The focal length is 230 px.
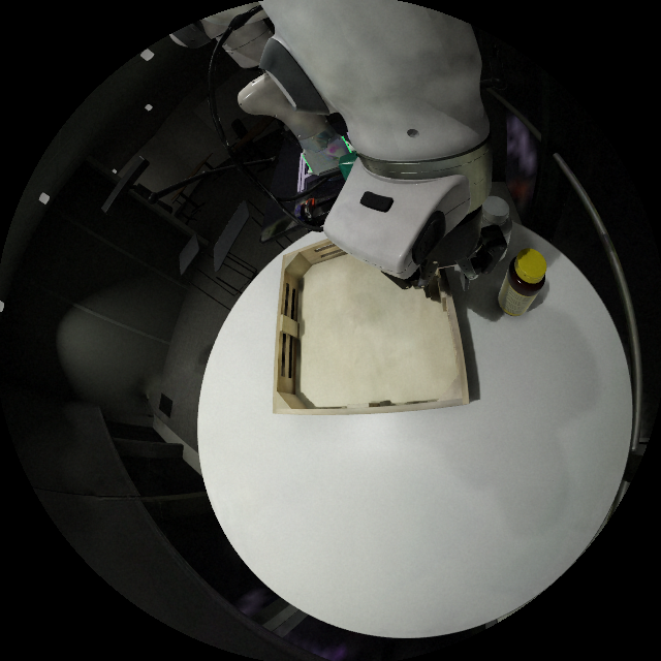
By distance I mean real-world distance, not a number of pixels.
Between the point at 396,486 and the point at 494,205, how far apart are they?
416 mm

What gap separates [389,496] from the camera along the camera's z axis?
0.900ft

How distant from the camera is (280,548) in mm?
310

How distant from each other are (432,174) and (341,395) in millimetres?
325

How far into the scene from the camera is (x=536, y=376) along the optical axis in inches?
8.99

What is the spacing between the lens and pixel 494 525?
0.185 m

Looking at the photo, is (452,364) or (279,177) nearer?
(452,364)

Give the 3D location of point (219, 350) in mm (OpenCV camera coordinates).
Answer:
(-284, 51, 546)

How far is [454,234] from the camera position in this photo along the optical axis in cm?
13.9

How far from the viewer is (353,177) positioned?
0.127 m

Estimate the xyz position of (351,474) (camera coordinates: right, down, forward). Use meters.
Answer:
(0.033, 0.223, 0.312)

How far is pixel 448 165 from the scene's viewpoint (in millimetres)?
85

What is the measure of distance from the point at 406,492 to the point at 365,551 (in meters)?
0.136

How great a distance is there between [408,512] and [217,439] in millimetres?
438

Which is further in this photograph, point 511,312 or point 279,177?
point 279,177

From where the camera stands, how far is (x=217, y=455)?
45.1cm

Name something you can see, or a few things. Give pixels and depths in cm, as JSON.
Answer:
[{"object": "yellow bottle", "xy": [515, 301], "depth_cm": 22.8}]

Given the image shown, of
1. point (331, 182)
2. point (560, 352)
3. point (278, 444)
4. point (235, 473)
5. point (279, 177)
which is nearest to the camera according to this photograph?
point (560, 352)
